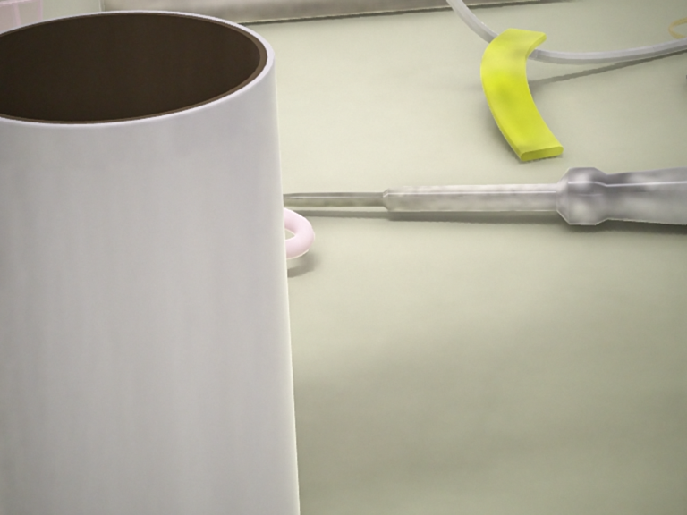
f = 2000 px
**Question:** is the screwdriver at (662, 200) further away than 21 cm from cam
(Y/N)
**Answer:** Y.

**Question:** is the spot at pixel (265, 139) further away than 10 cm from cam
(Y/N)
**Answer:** Y.

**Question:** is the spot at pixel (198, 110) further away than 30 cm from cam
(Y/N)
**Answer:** N.

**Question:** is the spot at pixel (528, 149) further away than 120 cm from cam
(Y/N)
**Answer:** N.

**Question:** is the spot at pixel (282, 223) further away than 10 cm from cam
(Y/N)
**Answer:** Y.

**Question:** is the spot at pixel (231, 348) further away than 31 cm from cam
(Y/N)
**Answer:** N.

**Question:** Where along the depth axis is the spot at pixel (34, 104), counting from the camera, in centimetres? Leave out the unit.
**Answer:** 26.1

